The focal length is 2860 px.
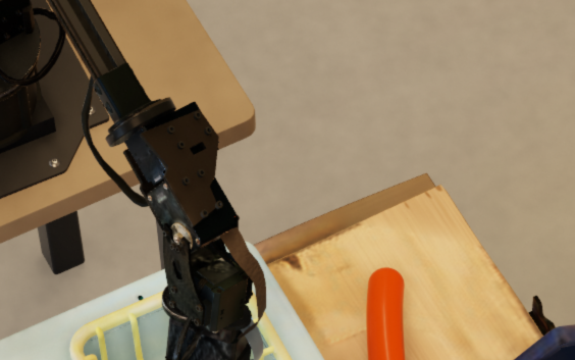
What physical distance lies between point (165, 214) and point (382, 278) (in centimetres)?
26.6

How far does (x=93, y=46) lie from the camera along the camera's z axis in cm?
180.9

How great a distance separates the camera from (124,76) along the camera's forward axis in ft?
5.928

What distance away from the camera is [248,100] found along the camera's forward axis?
2.177 m

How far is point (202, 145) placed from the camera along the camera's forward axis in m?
1.813

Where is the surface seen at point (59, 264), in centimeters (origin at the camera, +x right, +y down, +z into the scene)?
(-23.5, 8.7, 295.7)

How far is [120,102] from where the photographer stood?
180.3 centimetres

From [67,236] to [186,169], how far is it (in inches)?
44.89

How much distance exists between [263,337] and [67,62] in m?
0.362

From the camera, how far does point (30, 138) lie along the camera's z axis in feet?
7.058

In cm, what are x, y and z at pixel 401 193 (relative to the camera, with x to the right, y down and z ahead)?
(8.4, 1.0, 211.4)

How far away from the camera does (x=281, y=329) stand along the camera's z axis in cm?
193.6

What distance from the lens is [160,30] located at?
2.218 meters

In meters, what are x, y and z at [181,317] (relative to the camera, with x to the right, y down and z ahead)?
(-0.068, 0.088, 1.835)

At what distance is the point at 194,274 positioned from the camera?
181.4cm

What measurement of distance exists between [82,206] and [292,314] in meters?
0.268
